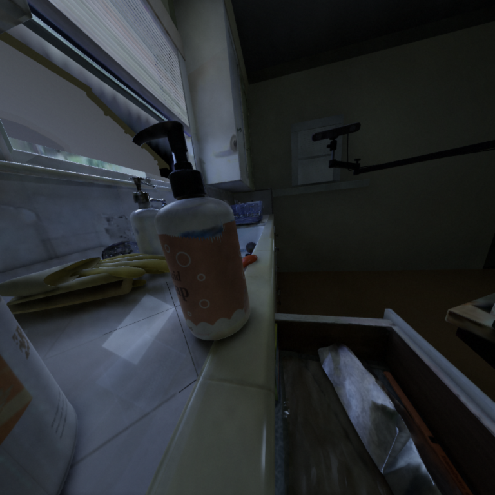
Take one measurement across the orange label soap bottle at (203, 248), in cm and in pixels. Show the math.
Physical span ≈ 17.2 cm
Edge pixels: (167, 132), (230, 335)
Span in the image = √((230 − 167)² + (335 − 132)²) = 213 px
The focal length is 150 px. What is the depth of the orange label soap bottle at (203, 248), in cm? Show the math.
Depth = focal length × physical span / span in the image = 150 × 17.2 / 213 = 12.1 cm
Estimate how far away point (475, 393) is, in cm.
16.0
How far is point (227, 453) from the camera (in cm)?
7.1
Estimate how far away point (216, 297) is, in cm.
11.9
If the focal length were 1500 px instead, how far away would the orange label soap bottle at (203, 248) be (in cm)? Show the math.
Depth = focal length × physical span / span in the image = 1500 × 17.2 / 213 = 121.1 cm
